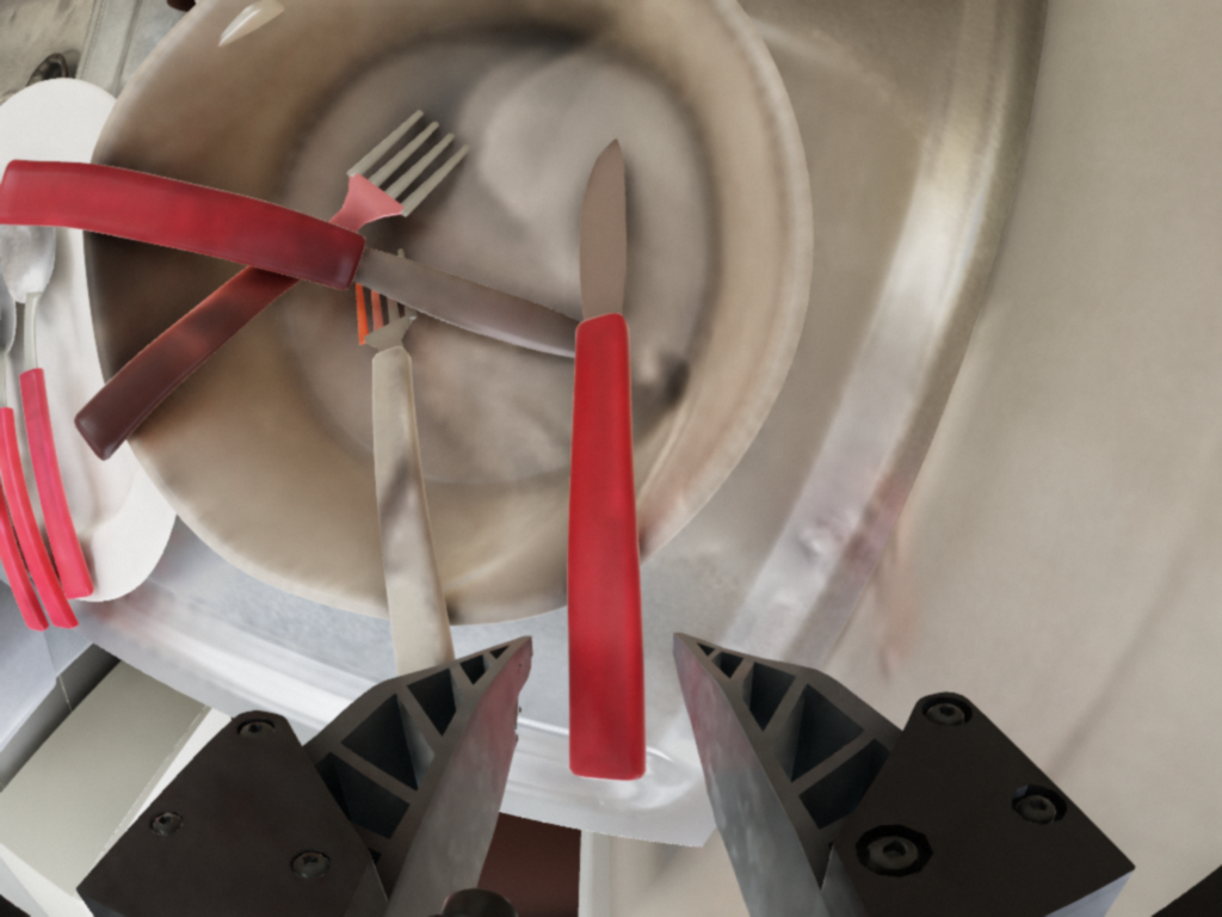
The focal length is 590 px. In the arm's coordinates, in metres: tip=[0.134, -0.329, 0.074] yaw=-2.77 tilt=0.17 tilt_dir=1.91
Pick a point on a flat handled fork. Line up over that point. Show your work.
Flat handled fork: at (406, 512)
Where the gripper would land: (602, 630)
Gap right in the image: about -0.047 m
Gap up in the image: about 0.018 m
Image right, in the arm's axes = (cos(yaw), sin(yaw)) = (cos(-2.77), sin(-2.77)) = (-0.932, -0.363)
Image up, in the arm's axes = (-sin(yaw), cos(yaw)) = (0.363, -0.932)
Move = gap right * image right + gap up * image up = -0.047 * (-0.932, -0.363) + 0.018 * (0.363, -0.932) = (0.050, 0.000) m
Target = tip + move = (0.134, -0.329) + (0.050, 0.000) = (0.184, -0.329) m
Distance to move = sqrt(0.050^2 + 0.000^2) = 0.050 m
Lined up to begin with (within 0.02 m)? 0.050 >= 0.02, so no
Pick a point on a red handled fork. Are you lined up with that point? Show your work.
Red handled fork: at (166, 375)
Where the gripper would land: (602, 630)
Gap right in the image: about -0.108 m
Gap up in the image: about 0.056 m
Image right, in the arm's axes = (cos(yaw), sin(yaw)) = (cos(-2.77), sin(-2.77)) = (-0.932, -0.363)
Image up, in the arm's axes = (-sin(yaw), cos(yaw)) = (0.363, -0.932)
Move = gap right * image right + gap up * image up = -0.108 * (-0.932, -0.363) + 0.056 * (0.363, -0.932) = (0.121, -0.013) m
Target = tip + move = (0.134, -0.329) + (0.121, -0.013) = (0.255, -0.342) m
Distance to move = sqrt(0.121^2 + (-0.013)^2) = 0.122 m
Lined up (within 0.02 m)? 0.122 >= 0.02, so no
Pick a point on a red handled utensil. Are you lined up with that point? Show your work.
Red handled utensil: at (408, 281)
Where the gripper would land: (602, 630)
Gap right in the image: about -0.051 m
Gap up in the image: about 0.070 m
Image right, in the arm's axes = (cos(yaw), sin(yaw)) = (cos(-2.77), sin(-2.77)) = (-0.932, -0.363)
Image up, in the arm's axes = (-sin(yaw), cos(yaw)) = (0.363, -0.932)
Move = gap right * image right + gap up * image up = -0.051 * (-0.932, -0.363) + 0.070 * (0.363, -0.932) = (0.073, -0.047) m
Target = tip + move = (0.134, -0.329) + (0.073, -0.047) = (0.207, -0.376) m
Distance to move = sqrt(0.073^2 + (-0.047)^2) = 0.087 m
Lined up (within 0.02 m)? 0.087 >= 0.02, so no
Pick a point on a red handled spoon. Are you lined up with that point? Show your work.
Red handled spoon: at (19, 247)
Where the gripper would land: (602, 630)
Gap right in the image: about -0.267 m
Gap up in the image: about 0.117 m
Image right, in the arm's axes = (cos(yaw), sin(yaw)) = (cos(-2.77), sin(-2.77)) = (-0.932, -0.363)
Image up, in the arm's axes = (-sin(yaw), cos(yaw)) = (0.363, -0.932)
Move = gap right * image right + gap up * image up = -0.267 * (-0.932, -0.363) + 0.117 * (0.363, -0.932) = (0.291, -0.012) m
Target = tip + move = (0.134, -0.329) + (0.291, -0.012) = (0.425, -0.341) m
Distance to move = sqrt(0.291^2 + (-0.012)^2) = 0.291 m
Lined up (within 0.02 m)? 0.291 >= 0.02, so no
